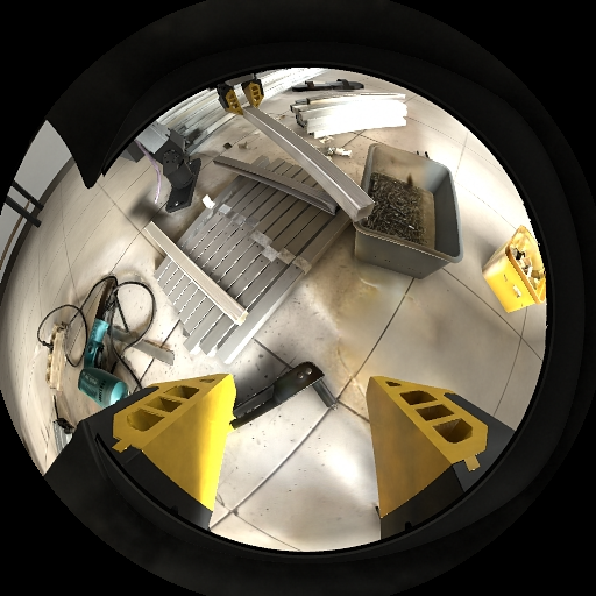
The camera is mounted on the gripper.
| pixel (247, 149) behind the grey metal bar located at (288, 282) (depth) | 164 millimetres. |
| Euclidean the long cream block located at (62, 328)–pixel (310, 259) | 732 millimetres. |
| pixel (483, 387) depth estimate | 266 millimetres. |
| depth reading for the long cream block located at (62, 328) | 351 millimetres. |
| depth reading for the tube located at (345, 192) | 205 millimetres. |
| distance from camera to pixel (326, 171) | 216 millimetres. |
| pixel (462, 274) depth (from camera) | 335 millimetres. |
